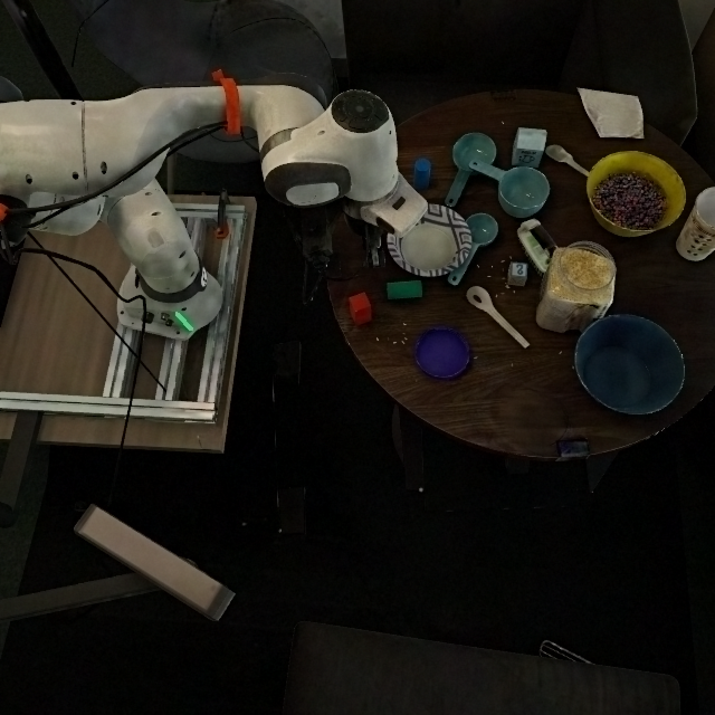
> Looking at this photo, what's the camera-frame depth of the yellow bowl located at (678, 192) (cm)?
126cm
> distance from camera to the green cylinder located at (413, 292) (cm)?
123cm
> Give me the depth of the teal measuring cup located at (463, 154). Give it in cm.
136cm
